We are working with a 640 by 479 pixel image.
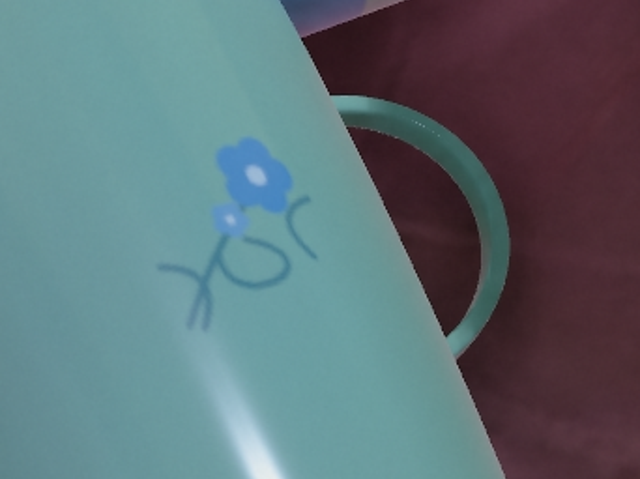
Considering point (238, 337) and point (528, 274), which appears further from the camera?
point (528, 274)

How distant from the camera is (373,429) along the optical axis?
0.42m

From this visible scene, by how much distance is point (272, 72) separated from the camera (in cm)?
44.4

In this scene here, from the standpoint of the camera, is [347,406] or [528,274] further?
[528,274]

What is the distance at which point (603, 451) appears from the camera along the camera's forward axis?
0.48m

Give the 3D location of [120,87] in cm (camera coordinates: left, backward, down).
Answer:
(2.4, -42.7, -1.9)

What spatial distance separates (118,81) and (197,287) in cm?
2.9

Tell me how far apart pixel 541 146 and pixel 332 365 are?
101mm

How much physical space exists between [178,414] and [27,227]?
3.0cm

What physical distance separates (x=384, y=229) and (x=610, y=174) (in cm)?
6.9

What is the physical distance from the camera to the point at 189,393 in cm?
41.3

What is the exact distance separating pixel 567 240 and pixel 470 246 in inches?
0.56

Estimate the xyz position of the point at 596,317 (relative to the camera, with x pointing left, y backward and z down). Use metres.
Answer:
(-0.039, -0.495, 0.011)

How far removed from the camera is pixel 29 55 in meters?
0.43

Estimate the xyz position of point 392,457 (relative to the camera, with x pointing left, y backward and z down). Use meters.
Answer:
(-0.009, -0.419, 0.026)

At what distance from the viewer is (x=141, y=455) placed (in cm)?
41.0

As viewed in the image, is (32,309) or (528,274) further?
(528,274)

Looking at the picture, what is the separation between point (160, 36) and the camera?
0.43 meters

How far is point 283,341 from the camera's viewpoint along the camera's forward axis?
419 mm

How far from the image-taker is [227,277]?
1.378 ft

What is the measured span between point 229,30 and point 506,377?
0.258 ft
